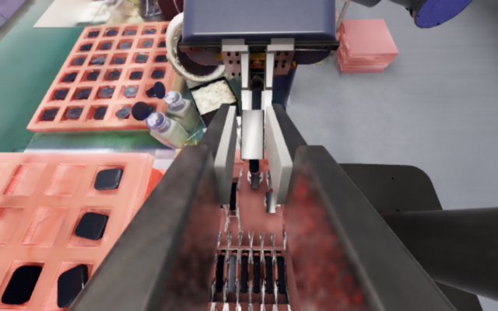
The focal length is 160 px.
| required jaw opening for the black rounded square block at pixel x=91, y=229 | 41 mm |
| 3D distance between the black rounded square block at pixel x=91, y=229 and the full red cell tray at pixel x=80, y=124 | 348 mm |
